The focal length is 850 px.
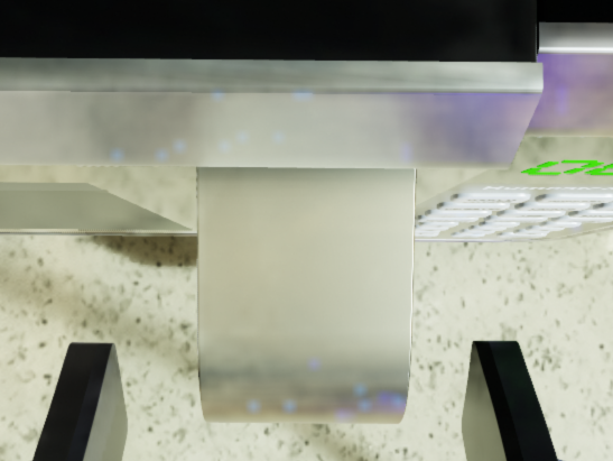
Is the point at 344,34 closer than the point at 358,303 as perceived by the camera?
Yes

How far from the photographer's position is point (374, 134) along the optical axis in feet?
0.332

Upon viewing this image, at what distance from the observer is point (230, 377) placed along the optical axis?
11.9cm

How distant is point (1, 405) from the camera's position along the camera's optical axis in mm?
364

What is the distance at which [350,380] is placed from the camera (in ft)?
0.392

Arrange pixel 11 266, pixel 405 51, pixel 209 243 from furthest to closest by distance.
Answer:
pixel 11 266, pixel 209 243, pixel 405 51

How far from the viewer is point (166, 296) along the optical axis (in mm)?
369

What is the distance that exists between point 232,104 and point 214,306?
0.107 feet

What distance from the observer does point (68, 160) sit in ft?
0.352

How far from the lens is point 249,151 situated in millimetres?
105

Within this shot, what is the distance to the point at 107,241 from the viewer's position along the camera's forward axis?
1.216ft

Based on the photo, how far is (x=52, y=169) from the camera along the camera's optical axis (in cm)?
12.2

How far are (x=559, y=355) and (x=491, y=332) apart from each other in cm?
3.1

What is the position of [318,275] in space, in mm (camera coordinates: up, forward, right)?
(-6, 116, 2)

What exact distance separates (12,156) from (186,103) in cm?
2.6

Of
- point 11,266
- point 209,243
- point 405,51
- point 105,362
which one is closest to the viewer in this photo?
point 405,51

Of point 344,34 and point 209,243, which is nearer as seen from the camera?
point 344,34

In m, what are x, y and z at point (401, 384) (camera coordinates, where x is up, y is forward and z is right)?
(-0.022, 0.120, 0.013)

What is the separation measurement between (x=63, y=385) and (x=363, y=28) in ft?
0.245

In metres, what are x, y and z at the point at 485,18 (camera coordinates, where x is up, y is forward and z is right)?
(0.024, 0.094, 0.020)

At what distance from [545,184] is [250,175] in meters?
0.075

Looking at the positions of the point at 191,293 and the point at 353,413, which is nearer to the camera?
the point at 353,413

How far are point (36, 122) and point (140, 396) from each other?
0.282 m
